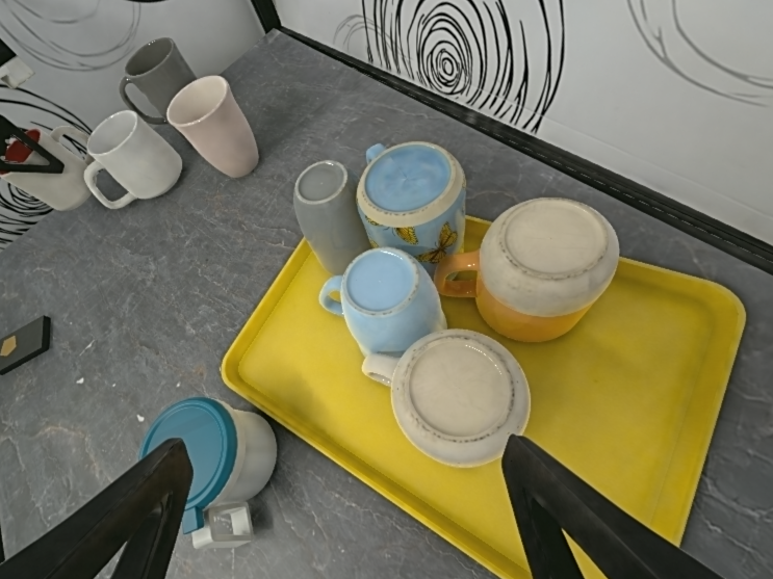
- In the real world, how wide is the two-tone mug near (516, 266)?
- 11.4 cm
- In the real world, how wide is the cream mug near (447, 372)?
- 8.4 cm
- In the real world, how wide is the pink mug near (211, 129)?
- 7.7 cm
